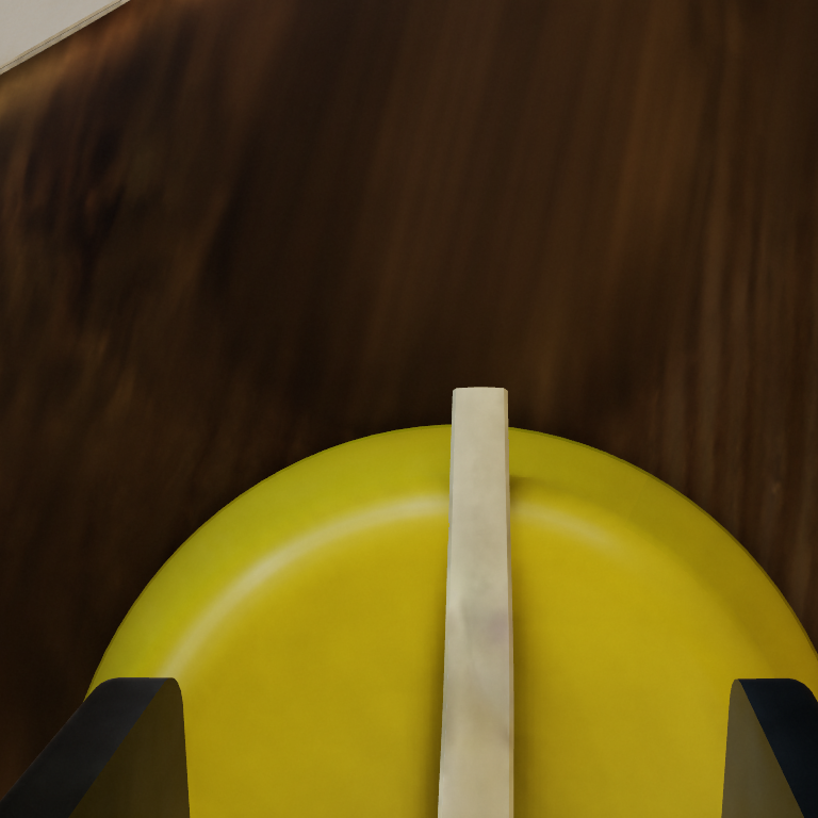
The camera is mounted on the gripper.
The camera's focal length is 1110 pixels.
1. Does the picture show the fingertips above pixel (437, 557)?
No
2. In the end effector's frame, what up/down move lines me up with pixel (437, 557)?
Down: 1.2 cm
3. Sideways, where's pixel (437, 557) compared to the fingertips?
Left: 0.7 cm
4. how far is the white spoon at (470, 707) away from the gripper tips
7.6 cm
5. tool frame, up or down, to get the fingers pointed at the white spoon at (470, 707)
Down
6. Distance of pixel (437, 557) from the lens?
19.1 cm
